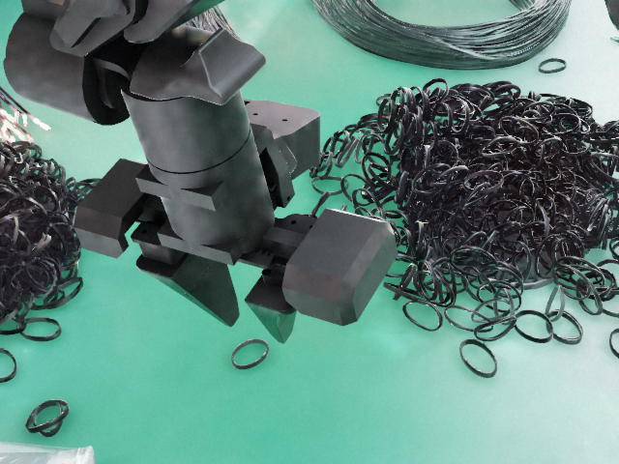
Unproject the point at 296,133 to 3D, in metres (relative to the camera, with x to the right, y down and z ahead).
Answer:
(-0.007, -0.055, 0.594)

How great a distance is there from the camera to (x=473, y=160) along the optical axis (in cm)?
82.7

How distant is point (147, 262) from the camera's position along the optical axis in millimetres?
617

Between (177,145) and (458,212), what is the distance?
322 mm

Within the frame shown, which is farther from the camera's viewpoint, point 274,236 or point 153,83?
point 274,236

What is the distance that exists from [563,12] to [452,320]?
0.482m

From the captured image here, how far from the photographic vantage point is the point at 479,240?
771 mm

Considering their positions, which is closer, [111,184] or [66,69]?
[66,69]

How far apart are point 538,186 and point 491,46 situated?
0.284 metres

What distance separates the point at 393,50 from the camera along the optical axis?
1077 mm

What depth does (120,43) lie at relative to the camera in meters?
0.533

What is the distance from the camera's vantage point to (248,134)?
0.542 meters

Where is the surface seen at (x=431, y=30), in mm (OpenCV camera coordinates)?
(122, -201, 1056)

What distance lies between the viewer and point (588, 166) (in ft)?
2.777

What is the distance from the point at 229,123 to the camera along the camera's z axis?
0.523m

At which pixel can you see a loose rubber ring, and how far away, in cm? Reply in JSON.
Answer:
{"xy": [247, 366], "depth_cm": 70.9}

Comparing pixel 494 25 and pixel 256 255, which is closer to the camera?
pixel 256 255

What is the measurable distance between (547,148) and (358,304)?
34.4 centimetres
